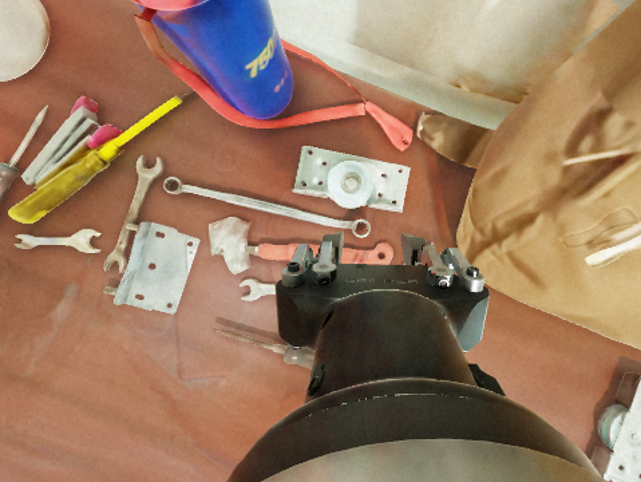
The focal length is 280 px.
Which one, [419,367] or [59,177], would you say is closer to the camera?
[419,367]

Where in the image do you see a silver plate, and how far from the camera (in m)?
[356, 185], 0.272 m

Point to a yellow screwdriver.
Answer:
(102, 158)

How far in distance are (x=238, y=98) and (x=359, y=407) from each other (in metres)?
0.264

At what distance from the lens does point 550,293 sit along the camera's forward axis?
207 millimetres

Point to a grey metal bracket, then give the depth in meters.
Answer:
(150, 251), 0.314 meters

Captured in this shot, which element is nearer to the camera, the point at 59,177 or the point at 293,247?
the point at 293,247

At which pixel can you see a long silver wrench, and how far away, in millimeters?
(254,204), 291 millimeters

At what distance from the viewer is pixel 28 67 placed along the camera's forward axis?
33.6cm

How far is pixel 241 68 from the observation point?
0.694ft

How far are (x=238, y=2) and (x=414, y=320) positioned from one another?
0.196 metres

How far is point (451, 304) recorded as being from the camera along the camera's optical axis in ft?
0.336

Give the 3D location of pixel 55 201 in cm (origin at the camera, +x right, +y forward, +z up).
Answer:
(-25.2, 31.9, 3.9)

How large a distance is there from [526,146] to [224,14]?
0.675 ft

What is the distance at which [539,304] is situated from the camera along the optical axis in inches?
8.72

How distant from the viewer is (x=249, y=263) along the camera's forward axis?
298 mm

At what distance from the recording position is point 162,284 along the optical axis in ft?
1.022

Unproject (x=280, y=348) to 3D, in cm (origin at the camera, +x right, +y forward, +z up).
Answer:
(-3.4, 28.0, -10.4)

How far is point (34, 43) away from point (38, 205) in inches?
6.40

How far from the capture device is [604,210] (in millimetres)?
148

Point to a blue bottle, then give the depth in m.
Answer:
[210, 38], 0.180 m

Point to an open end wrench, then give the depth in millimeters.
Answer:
[80, 245], 322 millimeters

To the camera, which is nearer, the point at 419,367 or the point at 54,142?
the point at 419,367
